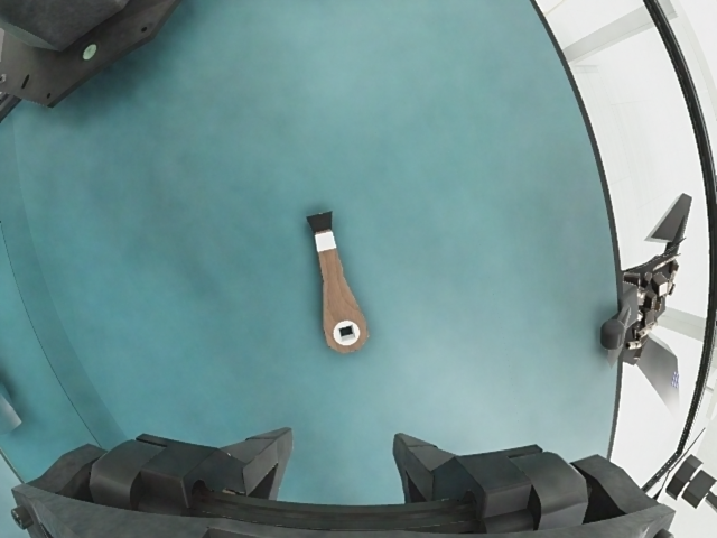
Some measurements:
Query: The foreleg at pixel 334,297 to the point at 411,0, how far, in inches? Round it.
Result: 8 inches
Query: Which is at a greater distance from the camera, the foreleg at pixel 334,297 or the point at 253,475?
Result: The foreleg at pixel 334,297
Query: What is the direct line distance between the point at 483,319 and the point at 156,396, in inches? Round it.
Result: 9 inches
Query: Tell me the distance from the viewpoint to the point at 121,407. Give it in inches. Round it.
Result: 7 inches
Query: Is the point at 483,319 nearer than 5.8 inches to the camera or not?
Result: No
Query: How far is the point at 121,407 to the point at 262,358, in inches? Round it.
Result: 5 inches
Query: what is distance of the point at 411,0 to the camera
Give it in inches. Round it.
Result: 6 inches
